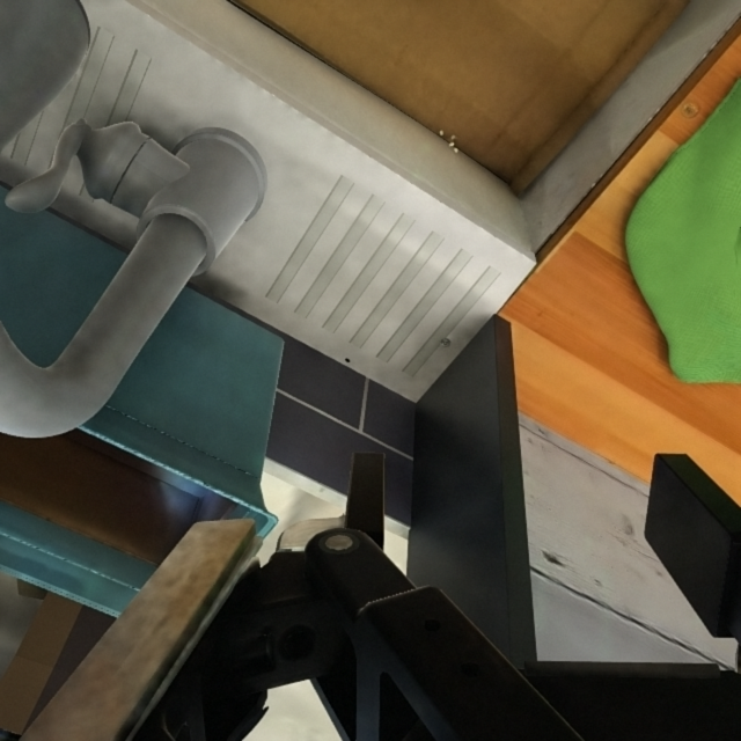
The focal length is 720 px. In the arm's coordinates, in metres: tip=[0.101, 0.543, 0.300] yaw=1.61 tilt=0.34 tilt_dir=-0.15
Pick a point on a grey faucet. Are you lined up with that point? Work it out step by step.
Grey faucet: at (139, 295)
Spot straight below the gripper: (467, 91)
Offset right in the image ~ -0.121 m
Offset up in the image ~ -0.008 m
Image right, in the arm's axes = (cos(yaw), sin(yaw)) = (cos(1.61), sin(1.61)) = (-0.039, 0.999)
Image up, in the arm's axes = (-sin(yaw), cos(yaw)) = (-0.999, -0.039)
Move = offset right * image right + offset up * image up = -0.121 * (-0.039, 0.999) + (-0.008) * (-0.999, -0.039) = (0.013, -0.121) m
Target = tip + move = (0.101, 0.543) + (0.013, -0.121) = (0.114, 0.422) m
Distance to move = sqrt(0.013**2 + (-0.121)**2) = 0.122 m
Lined up (within 0.02 m)? 0.122 >= 0.02, so no
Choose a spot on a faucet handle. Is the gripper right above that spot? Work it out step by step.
Faucet handle: at (105, 160)
Spot straight below the gripper: (467, 91)
Offset right in the image ~ -0.157 m
Offset up in the image ~ 0.013 m (measured parallel to the ground, though from here the point appears below the landing spot)
Image right, in the arm's axes = (cos(yaw), sin(yaw)) = (cos(1.61), sin(1.61)) = (-0.039, 0.999)
Image up, in the arm's axes = (-sin(yaw), cos(yaw)) = (-0.999, -0.039)
Move = offset right * image right + offset up * image up = -0.157 * (-0.039, 0.999) + 0.013 * (-0.999, -0.039) = (-0.007, -0.157) m
Target = tip + move = (0.101, 0.543) + (-0.007, -0.157) = (0.094, 0.386) m
Distance to move = sqrt((-0.007)**2 + (-0.157)**2) = 0.157 m
Lined up (within 0.02 m)? 0.157 >= 0.02, so no
